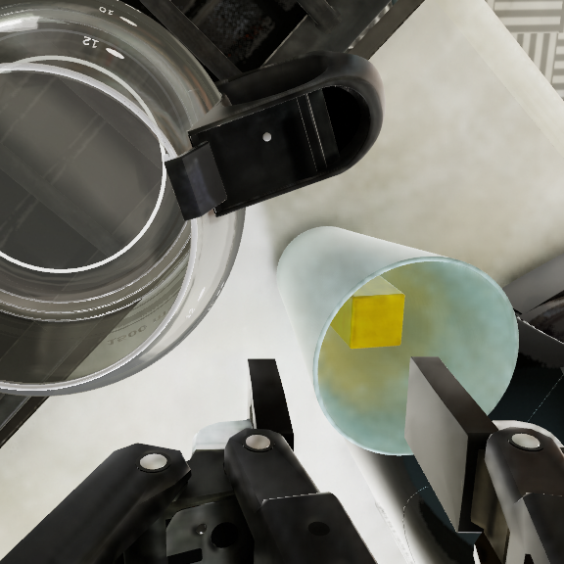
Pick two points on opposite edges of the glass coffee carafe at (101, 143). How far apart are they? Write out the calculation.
Actual span ≈ 12.8 cm
Edge pixels: (44, 396), (133, 7)
Span in pixels = sqrt((133 - 44)^2 + (396 - 7)^2) = 399 px
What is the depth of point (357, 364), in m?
0.357
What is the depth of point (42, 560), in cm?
9.2
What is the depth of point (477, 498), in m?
0.130
